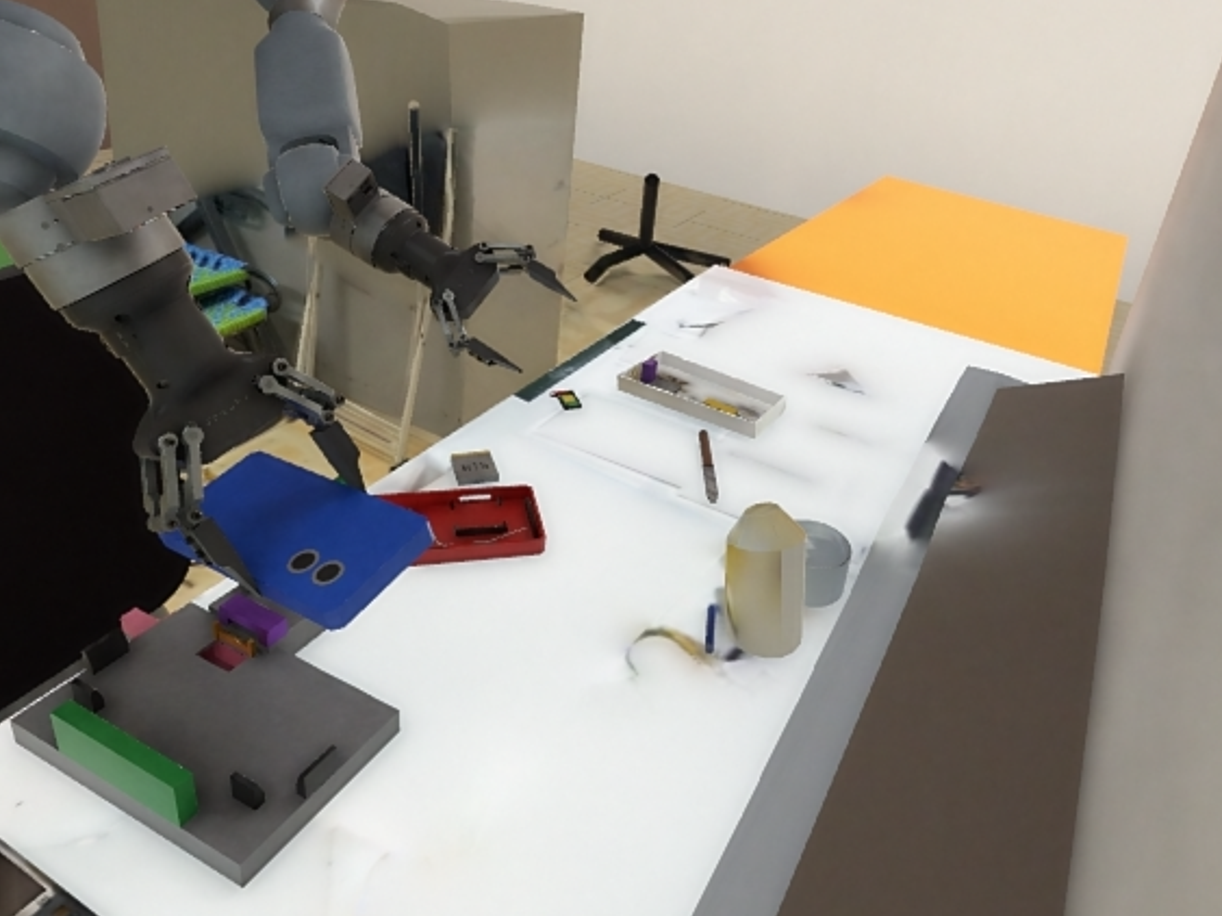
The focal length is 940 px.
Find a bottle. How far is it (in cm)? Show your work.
Location: (767, 563)
Edges: (766, 538), (766, 657)
Size in the image = 657 - 538 = 119 px
Actual size ≈ 9.6 cm
Depth = focal length · actual size / size in the image = 940 · 9.6 / 119 = 75.8 cm
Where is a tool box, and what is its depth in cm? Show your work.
Location: (752, 398)
Edges: (631, 366), (776, 419)
Size in the image = √((776 - 631)² + (419 - 366)²) = 154 px
Actual size ≈ 18.2 cm
Depth = focal length · actual size / size in the image = 940 · 18.2 / 154 = 111.1 cm
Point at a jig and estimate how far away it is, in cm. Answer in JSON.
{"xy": [263, 762], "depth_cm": 57.1}
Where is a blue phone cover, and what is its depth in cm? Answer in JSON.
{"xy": [324, 574], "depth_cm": 55.6}
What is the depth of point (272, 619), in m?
0.65
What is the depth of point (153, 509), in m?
0.53
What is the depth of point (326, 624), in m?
0.54
